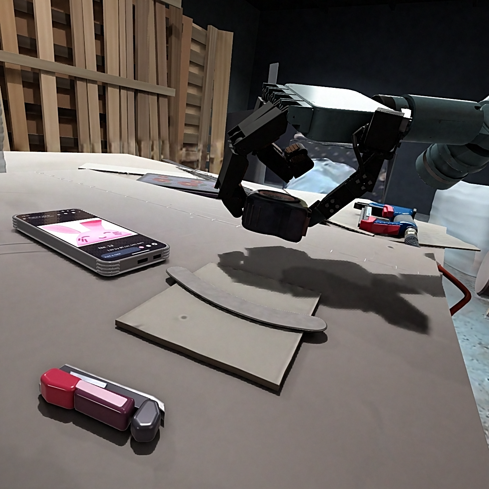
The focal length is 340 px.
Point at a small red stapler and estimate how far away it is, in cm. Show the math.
Pixel: (123, 403)
Opposite edges: (93, 418), (110, 380)
Size in the image = √((110 - 93)² + (418 - 380)²) = 42 px
True size ≈ 1.9 cm
Depth = focal length × true size / size in the image = 340 × 1.9 / 42 = 15.4 cm
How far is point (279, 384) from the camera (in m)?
0.18
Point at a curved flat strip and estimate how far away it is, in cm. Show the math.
Pixel: (190, 284)
Opposite edges: (170, 276), (320, 332)
Size in the image = √((320 - 170)² + (332 - 276)²) = 160 px
True size ≈ 12.8 cm
Depth = focal length × true size / size in the image = 340 × 12.8 / 160 = 27.2 cm
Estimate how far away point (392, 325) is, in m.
0.27
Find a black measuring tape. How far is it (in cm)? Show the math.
Pixel: (289, 226)
Opposite edges: (244, 205), (309, 223)
Size in the image = √((309 - 244)² + (223 - 205)²) = 67 px
True size ≈ 6.6 cm
Depth = focal length × true size / size in the image = 340 × 6.6 / 67 = 33.5 cm
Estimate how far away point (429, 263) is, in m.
0.45
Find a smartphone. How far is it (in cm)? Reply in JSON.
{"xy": [72, 227], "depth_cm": 34.4}
